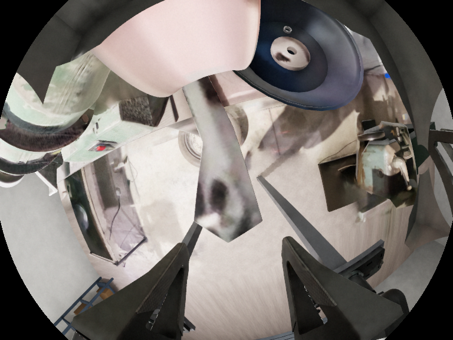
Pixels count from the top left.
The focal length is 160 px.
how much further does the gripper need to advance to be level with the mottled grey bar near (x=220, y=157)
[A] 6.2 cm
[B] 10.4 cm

B

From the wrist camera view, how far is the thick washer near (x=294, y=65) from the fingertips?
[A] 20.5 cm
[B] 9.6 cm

A

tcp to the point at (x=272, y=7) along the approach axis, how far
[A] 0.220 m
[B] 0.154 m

B

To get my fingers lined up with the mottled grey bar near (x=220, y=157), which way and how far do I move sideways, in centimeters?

left by 1.3 cm

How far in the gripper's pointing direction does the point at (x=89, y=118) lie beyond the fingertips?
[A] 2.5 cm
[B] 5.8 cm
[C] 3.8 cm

B

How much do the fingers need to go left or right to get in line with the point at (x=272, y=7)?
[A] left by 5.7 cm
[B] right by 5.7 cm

B

